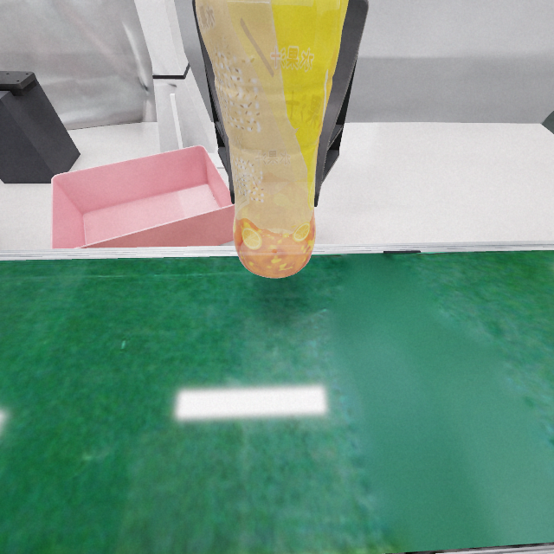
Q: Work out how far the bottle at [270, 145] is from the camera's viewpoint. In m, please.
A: 0.144 meters from the camera.
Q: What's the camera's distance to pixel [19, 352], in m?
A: About 0.247 meters.
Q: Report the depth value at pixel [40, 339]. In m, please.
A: Depth: 0.254 meters.
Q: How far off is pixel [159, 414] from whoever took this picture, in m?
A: Depth: 0.220 meters.
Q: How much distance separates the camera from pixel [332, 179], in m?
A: Its depth is about 0.753 meters.
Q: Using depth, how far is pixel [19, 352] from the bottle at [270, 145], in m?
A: I'd say 0.286 meters.
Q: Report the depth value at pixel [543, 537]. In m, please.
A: Roughly 0.182 meters from the viewpoint.
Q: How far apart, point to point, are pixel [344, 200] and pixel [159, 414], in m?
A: It's about 0.631 meters.
